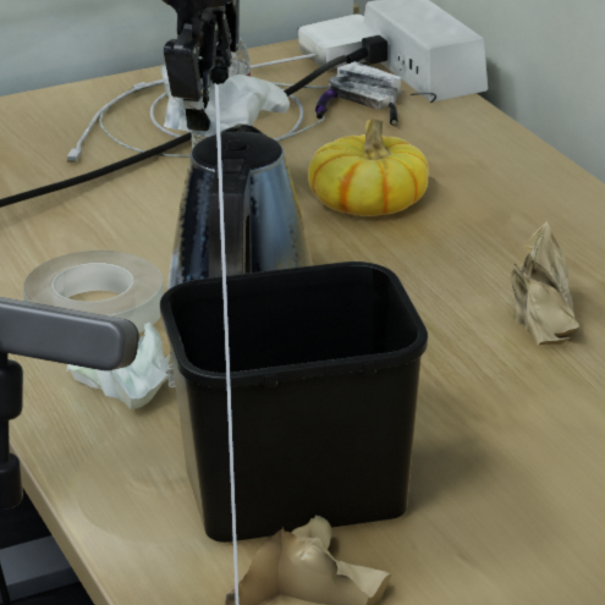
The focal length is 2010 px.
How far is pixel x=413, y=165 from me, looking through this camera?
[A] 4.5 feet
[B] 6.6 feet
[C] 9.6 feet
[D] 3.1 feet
[B]

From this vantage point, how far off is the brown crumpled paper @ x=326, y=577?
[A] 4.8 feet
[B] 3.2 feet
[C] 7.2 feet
[A]

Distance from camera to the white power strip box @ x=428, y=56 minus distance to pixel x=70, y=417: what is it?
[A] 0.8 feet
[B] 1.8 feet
[B]

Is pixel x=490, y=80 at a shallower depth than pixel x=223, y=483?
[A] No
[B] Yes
[A]

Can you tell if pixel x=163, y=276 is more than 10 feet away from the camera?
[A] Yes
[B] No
[B]

